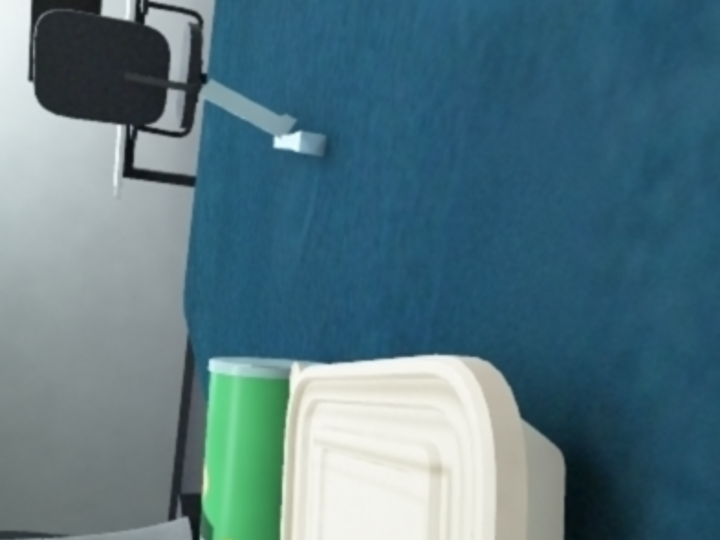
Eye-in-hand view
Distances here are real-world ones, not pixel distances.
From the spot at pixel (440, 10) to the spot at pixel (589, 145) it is 14.0 cm.
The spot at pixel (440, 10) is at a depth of 33.3 cm.
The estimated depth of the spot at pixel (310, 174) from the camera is 51.8 cm.
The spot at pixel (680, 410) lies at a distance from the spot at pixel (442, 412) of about 6.0 cm.
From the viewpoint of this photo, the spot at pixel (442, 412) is 19.8 cm away.
